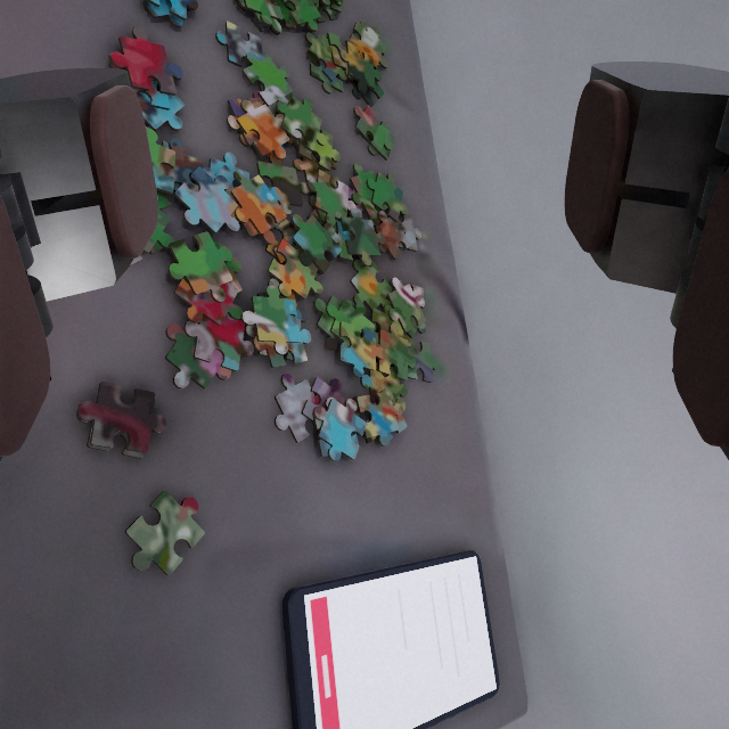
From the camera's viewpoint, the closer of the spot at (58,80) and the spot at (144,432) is the spot at (58,80).
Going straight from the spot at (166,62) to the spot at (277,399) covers 7.2 inches.
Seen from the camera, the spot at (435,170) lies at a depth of 19.0 inches.
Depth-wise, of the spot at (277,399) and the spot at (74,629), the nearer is the spot at (74,629).
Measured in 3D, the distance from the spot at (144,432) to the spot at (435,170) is 12.4 inches.
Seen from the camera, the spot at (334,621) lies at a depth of 12.1 inches.
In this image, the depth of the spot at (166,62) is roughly 12.8 inches.
